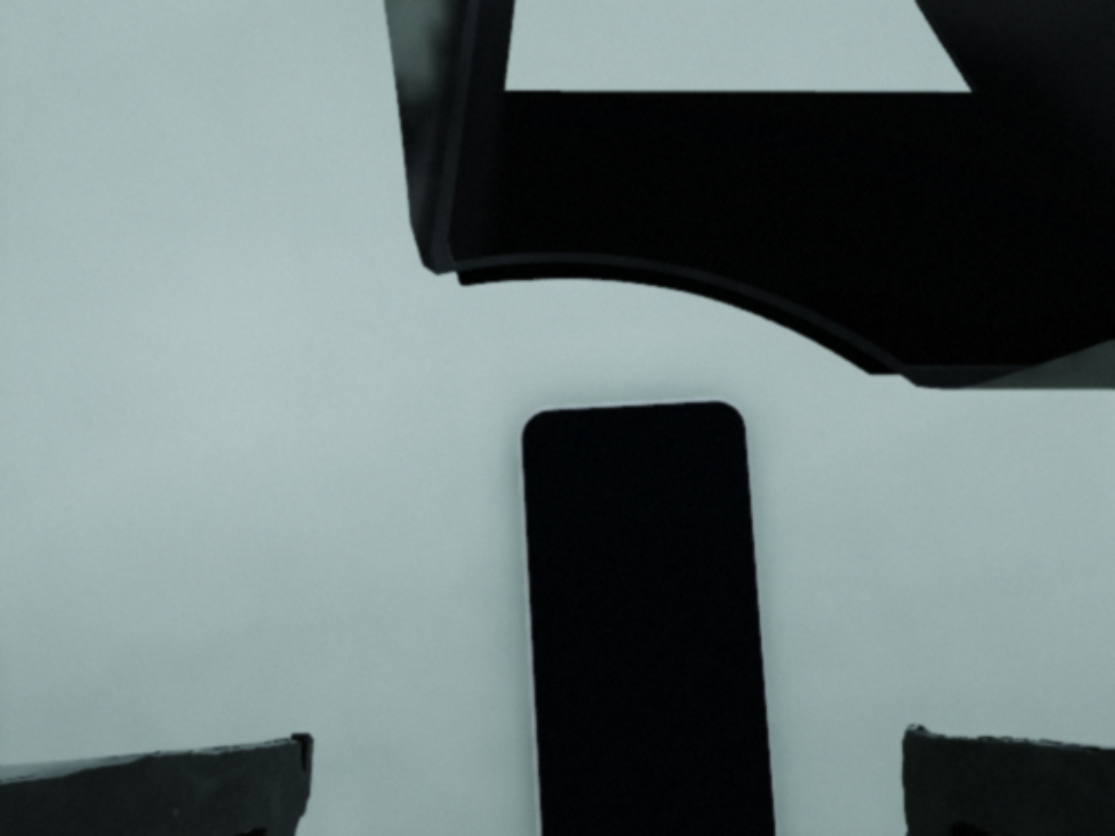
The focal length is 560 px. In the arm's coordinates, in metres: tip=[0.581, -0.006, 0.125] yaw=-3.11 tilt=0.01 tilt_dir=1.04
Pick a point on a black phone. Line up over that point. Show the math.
Black phone: at (697, 742)
Going straight down, the gripper lands at: (582, 619)
Error right in the picture ≈ 0.033 m
Error up in the picture ≈ -0.035 m
Picture right, in the arm's axes = (cos(yaw), sin(yaw)) = (cos(-3.11), sin(-3.11)) = (-1.000, -0.032)
Picture up, in the arm's axes = (-sin(yaw), cos(yaw)) = (0.032, -1.000)
Move = error right × picture right + error up × picture up = 0.033 × (-1.000, -0.032) + (-0.035) × (0.032, -1.000) = (-0.034, 0.034) m
Goal = tip + move = (0.581, -0.006) + (-0.034, 0.034) = (0.547, 0.028) m
Distance to move = √((-0.034)² + 0.034²) = 0.048 m
Lined up already (within 0.02 m)? 0.048 ≥ 0.02, so no
